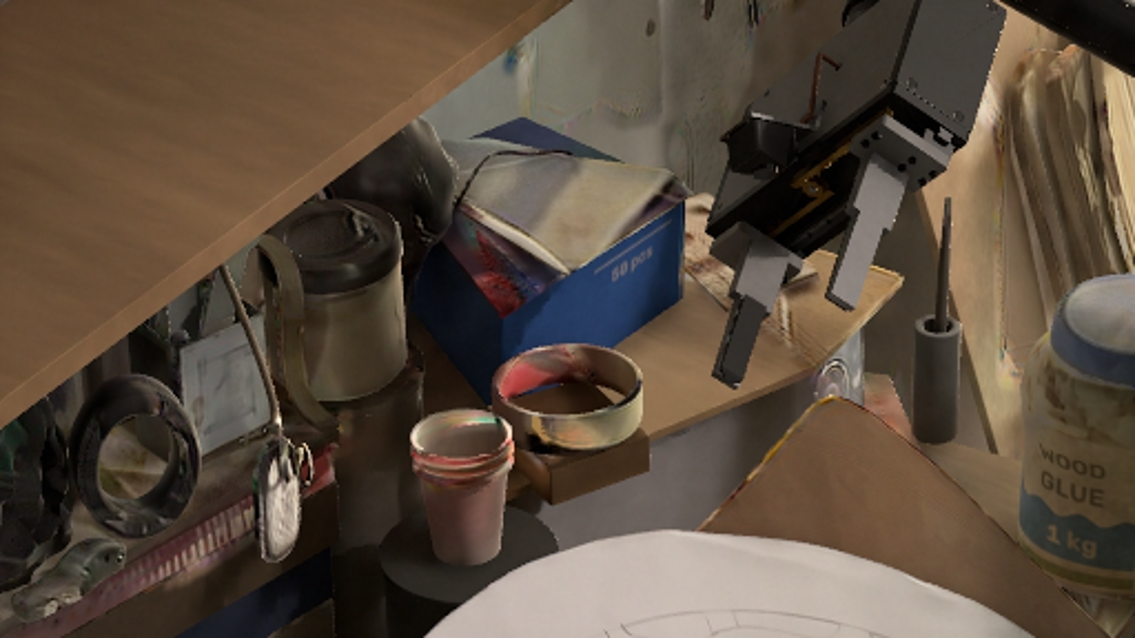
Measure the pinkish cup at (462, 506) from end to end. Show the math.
True span ≈ 7.4 cm
Edge pixels: (462, 410), (462, 564)
Apparent span = 564 - 410 = 154 px
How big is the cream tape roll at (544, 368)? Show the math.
True span ≈ 7.4 cm
Edge pixels: (492, 399), (642, 399)
Apparent span = 642 - 492 = 150 px
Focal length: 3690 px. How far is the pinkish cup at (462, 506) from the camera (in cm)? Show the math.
Distance = focal length * true span / apparent span = 3690 * 7.4 / 154 = 177.3 cm
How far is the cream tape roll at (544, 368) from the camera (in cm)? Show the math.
Distance = focal length * true span / apparent span = 3690 * 7.4 / 150 = 182.0 cm
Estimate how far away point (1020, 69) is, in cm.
239.5
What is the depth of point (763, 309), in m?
1.69
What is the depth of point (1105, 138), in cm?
239.6
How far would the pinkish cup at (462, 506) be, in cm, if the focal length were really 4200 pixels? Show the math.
Distance = focal length * true span / apparent span = 4200 * 7.4 / 154 = 201.8 cm
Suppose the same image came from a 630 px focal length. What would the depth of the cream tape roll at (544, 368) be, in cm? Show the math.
Distance = focal length * true span / apparent span = 630 * 7.4 / 150 = 31.1 cm
